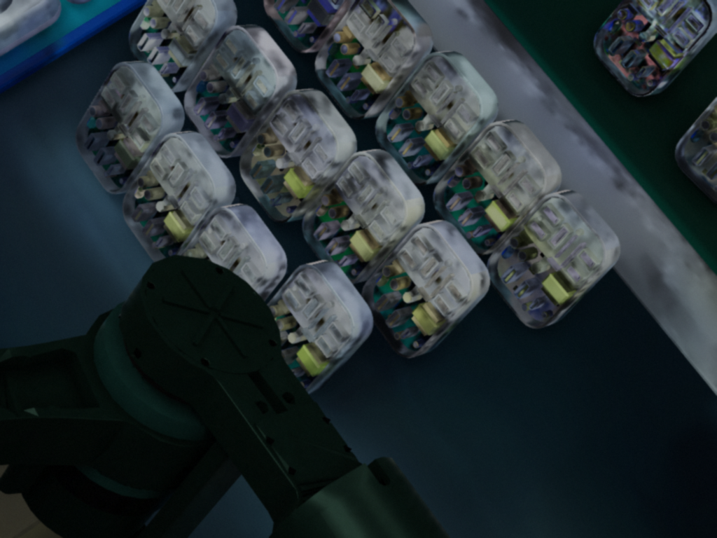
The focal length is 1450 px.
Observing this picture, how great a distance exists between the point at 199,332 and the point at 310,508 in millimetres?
84

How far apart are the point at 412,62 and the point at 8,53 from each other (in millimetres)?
291

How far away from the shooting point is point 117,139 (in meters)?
0.96

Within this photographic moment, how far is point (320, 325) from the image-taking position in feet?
2.91

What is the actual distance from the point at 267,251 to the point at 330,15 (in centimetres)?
18.3

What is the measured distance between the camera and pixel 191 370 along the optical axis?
1.791 ft

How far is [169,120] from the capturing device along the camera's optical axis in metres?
0.93

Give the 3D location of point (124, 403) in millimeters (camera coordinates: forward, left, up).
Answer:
(561, 90, -52)

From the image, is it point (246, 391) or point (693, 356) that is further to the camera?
point (693, 356)

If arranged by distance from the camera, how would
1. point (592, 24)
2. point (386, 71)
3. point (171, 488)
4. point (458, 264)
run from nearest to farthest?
point (171, 488) < point (458, 264) < point (386, 71) < point (592, 24)

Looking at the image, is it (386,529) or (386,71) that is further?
(386,71)

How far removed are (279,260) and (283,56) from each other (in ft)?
0.47

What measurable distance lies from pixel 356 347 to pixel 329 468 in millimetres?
346

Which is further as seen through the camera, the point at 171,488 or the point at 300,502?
the point at 171,488

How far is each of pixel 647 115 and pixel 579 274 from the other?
16.1 cm

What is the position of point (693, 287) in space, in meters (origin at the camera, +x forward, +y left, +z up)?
(0.938, -0.217, -0.012)

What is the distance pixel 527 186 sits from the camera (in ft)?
2.96

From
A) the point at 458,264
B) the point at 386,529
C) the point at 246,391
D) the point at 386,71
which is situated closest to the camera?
the point at 386,529

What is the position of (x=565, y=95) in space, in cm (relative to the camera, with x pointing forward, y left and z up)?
(99.6, -14.2, 11.9)

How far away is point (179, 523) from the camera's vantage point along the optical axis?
591mm

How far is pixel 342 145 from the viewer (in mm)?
913

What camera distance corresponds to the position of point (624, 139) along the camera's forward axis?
38.69 inches

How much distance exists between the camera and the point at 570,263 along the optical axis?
0.89 m
